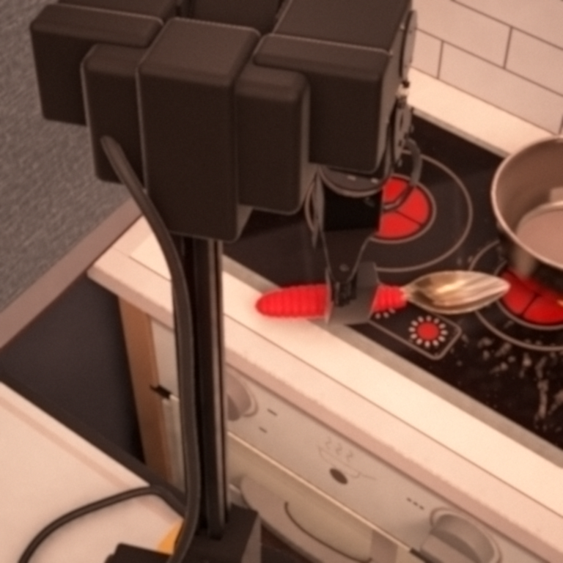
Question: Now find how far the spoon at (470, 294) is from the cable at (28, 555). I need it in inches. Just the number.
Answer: 12.2

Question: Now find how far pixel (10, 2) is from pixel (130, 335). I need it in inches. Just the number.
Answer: 10.8

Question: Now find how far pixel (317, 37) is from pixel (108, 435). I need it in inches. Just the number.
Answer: 26.0

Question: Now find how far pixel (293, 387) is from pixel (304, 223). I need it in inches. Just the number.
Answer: 5.0

